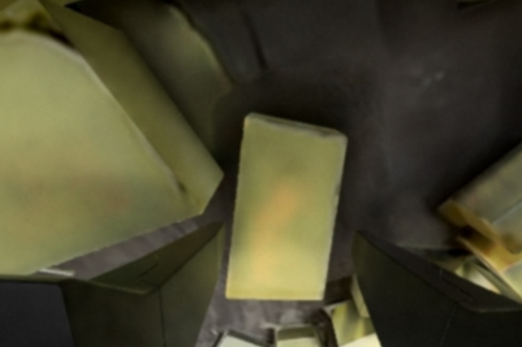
I need the width of the flat yellow foam block at x=297, y=185. Answer in a sentence. The flat yellow foam block at x=297, y=185 is approximately 35 mm in width.
checking depth order, the flat yellow foam block at x=297, y=185 or the thick yellow foam block at x=34, y=169 nearer the camera? Answer in a sentence. Of the flat yellow foam block at x=297, y=185 and the thick yellow foam block at x=34, y=169, the one in front from the camera's view is the thick yellow foam block.
